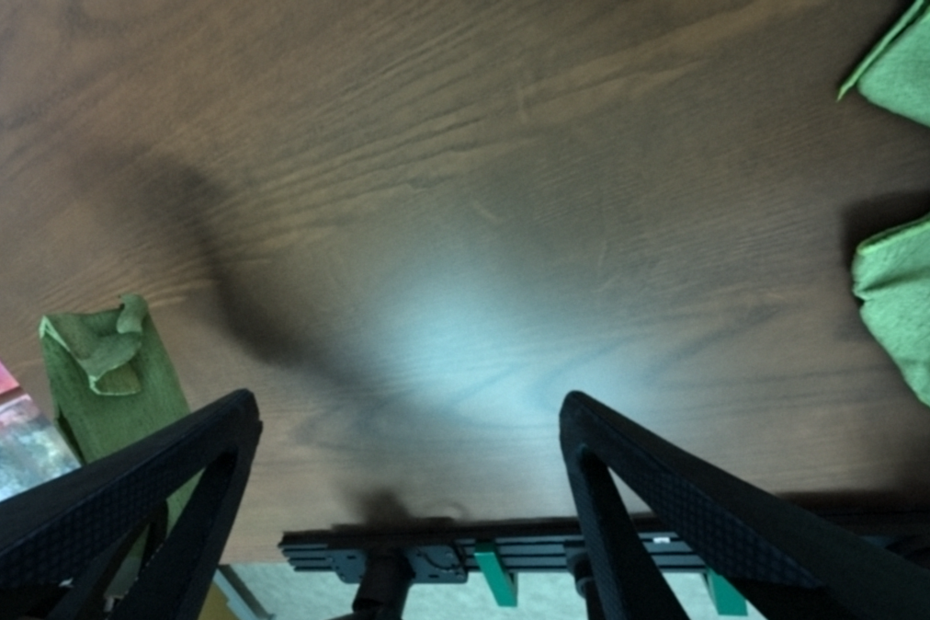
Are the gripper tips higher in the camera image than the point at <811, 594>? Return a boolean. True.
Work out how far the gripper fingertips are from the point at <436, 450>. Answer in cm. 33 centimetres away.
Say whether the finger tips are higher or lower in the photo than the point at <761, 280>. In the photo, the finger tips appear lower than the point at <761, 280>.
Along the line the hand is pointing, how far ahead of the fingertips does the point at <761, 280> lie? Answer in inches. About 6 inches along the axis.
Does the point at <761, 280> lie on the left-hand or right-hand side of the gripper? right
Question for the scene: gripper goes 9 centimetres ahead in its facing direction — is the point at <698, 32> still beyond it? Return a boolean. True
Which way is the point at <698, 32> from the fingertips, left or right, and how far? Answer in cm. For the point at <698, 32>: 18 centimetres to the right.
